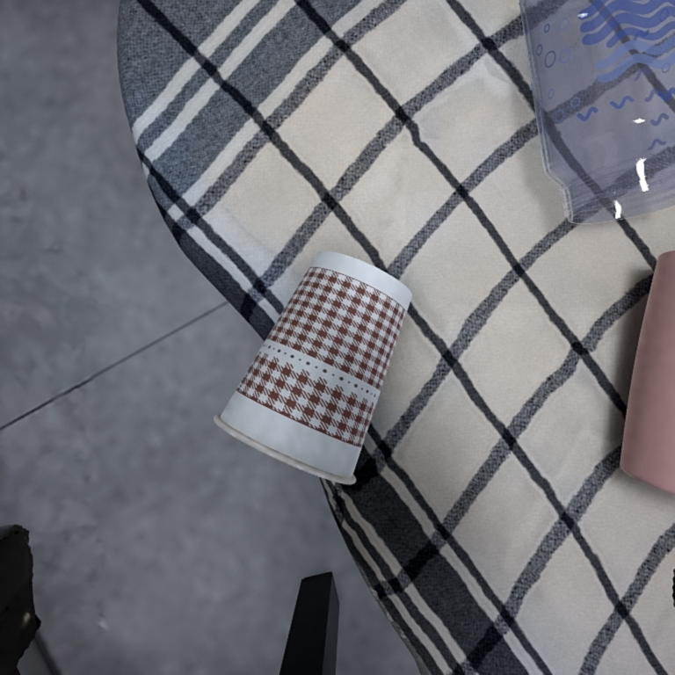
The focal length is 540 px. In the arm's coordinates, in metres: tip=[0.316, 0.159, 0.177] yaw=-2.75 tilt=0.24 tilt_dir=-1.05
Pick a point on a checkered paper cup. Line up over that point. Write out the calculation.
Checkered paper cup: pixel (320, 346)
Where the gripper would land: (354, 425)
Gap right in the image ≈ -0.015 m
Gap up in the image ≈ 0.035 m
Image right, in the arm's axes = (cos(yaw), sin(yaw)) = (cos(-2.75), sin(-2.75)) = (-0.924, -0.382)
Image up, in the arm's axes = (-sin(yaw), cos(yaw)) = (0.382, -0.924)
Move = gap right × image right + gap up × image up = -0.015 × (-0.924, -0.382) + 0.035 × (0.382, -0.924) = (0.027, -0.027) m
Target = tip + move = (0.316, 0.159) + (0.027, -0.027) = (0.343, 0.132) m
Length of the move = √(0.027² + (-0.027)²) = 0.038 m
Lined up before moving (within 0.02 m)? 0.038 ≥ 0.02, so no
